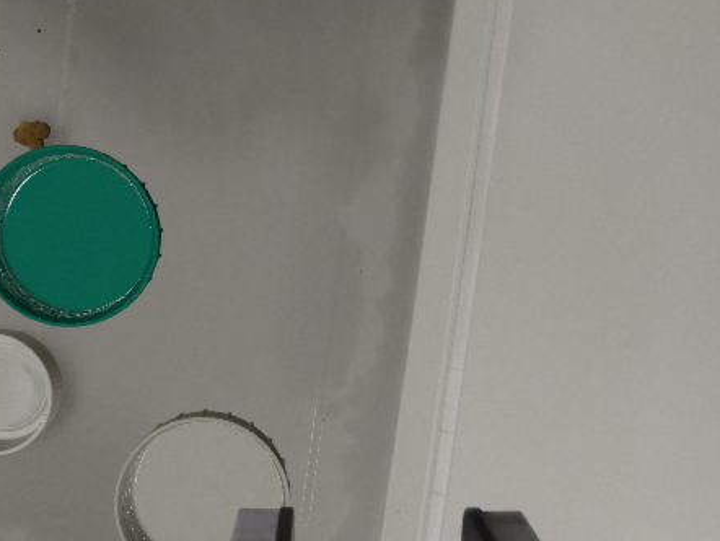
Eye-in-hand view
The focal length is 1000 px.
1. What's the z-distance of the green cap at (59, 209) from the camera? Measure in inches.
It's about 9.0 in away.
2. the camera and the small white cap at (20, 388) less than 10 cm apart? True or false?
False.
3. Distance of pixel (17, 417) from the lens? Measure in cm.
The depth is 23.1 cm.
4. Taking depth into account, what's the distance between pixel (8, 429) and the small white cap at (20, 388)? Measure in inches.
Looks like 0.4 in.
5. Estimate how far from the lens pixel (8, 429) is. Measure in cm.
It's roughly 23.1 cm from the lens.
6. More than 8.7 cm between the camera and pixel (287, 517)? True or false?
True.
